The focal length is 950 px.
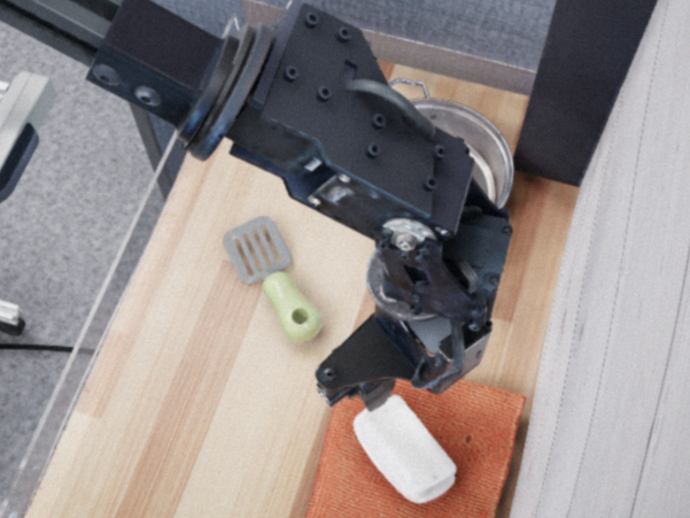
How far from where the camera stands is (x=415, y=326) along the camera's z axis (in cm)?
38.3

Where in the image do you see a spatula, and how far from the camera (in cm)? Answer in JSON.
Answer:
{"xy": [287, 299], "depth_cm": 55.1}

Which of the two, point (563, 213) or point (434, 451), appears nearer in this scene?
point (434, 451)

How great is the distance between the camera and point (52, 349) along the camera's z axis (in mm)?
1193

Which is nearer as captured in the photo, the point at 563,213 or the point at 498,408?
the point at 498,408

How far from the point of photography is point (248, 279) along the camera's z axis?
1.881ft

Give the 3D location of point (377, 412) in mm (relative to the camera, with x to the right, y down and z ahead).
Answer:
(17, 81, 496)

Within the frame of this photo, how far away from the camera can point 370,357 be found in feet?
1.374

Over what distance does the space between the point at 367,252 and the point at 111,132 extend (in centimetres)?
85.4

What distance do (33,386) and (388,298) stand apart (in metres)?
0.906

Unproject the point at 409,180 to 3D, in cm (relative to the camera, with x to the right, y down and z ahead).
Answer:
(2.1, -2.6, 31.1)

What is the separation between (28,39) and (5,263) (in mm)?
375

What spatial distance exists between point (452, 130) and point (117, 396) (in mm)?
267

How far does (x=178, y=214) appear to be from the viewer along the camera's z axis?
23.54 inches

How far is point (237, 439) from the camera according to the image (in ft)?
1.747

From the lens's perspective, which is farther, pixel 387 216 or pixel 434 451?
pixel 434 451

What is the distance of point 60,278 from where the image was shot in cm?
124.5

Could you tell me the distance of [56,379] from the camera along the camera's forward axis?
1182 millimetres
